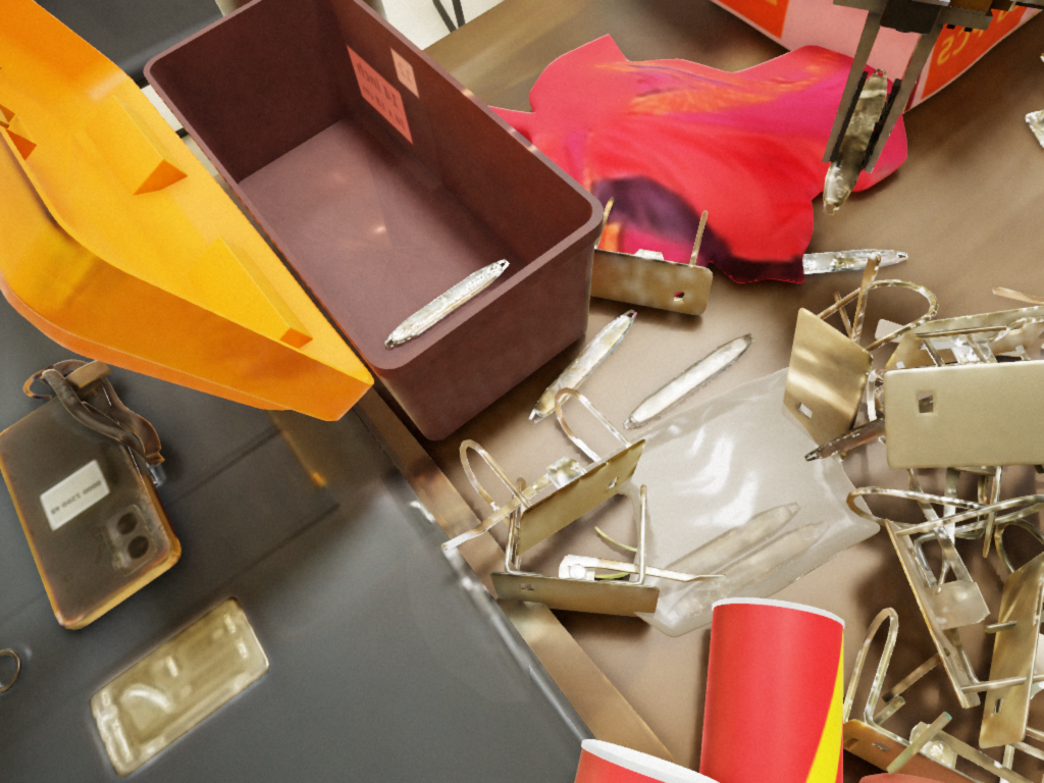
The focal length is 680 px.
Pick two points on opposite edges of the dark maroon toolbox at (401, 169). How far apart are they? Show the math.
Real size ≈ 16.8 cm
Endpoints: (286, 259), (486, 104)
Size in the image = √((486 - 286)² + (259 - 104)²) = 253 px
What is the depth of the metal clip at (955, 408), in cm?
37.4
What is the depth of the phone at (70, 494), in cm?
43.2
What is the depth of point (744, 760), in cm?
32.6
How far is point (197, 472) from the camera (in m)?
0.463
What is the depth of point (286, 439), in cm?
46.8
